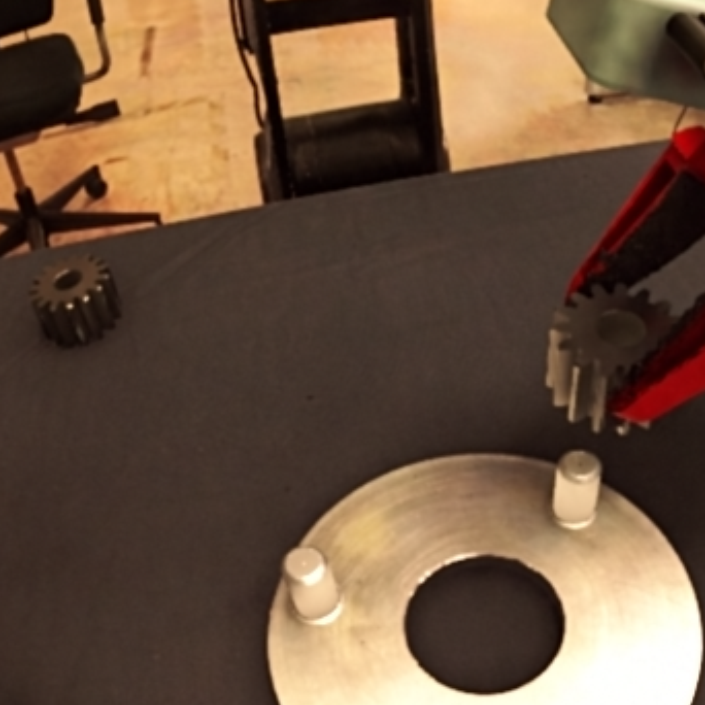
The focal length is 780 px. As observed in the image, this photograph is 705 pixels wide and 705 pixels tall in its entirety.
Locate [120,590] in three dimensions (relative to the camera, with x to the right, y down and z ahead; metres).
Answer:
(-0.085, 0.086, 0.267)

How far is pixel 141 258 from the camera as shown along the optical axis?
0.410 meters

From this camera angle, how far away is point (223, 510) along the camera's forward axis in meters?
0.288

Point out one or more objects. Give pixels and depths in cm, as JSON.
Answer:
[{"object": "silver gear", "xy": [64, 297], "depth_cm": 35.0}, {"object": "swivel chair", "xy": [36, 83], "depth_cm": 148.6}]

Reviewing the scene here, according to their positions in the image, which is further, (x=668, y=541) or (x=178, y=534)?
(x=178, y=534)

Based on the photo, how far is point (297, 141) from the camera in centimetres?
72.0

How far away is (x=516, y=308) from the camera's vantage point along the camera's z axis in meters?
0.350

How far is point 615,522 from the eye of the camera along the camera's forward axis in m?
0.253

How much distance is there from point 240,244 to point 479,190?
0.443 ft

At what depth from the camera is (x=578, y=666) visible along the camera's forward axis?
218 millimetres

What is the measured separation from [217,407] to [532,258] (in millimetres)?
168

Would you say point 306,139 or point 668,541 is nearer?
point 668,541

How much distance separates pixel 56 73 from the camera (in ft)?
4.959

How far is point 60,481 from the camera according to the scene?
0.305 m

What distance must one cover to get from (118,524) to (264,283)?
14.6 centimetres

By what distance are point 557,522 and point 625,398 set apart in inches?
2.76

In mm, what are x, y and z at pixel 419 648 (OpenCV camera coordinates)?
(19, 96, 240)
